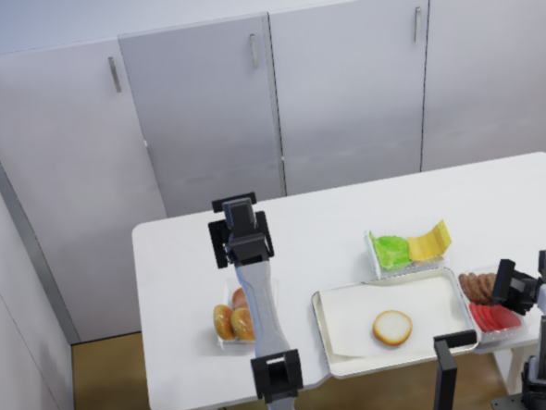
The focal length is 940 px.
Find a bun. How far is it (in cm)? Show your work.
Position in the image: (388, 325)
Opposite edges: (375, 319), (408, 336)
Span in pixels = sqrt((408 - 375)^2 + (336 - 319)^2) = 37 px
Physical span: about 9.1 cm
Distance from the camera = focal length * physical span / span in pixels = 940 * 9.1 / 37 = 231.2 cm
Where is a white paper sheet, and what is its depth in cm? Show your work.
Position in the image: (359, 310)
Opposite edges: (325, 322), (444, 312)
Span in pixels = sqrt((444 - 325)^2 + (322 - 312)^2) = 119 px
Physical span: about 29.7 cm
Distance from the camera = focal length * physical span / span in pixels = 940 * 29.7 / 119 = 234.6 cm
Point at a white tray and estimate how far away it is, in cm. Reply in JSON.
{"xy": [392, 361], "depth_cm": 223.8}
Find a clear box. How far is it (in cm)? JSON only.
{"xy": [420, 229], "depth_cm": 244.7}
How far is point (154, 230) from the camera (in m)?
2.527
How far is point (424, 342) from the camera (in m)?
2.264
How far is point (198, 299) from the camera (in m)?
2.378
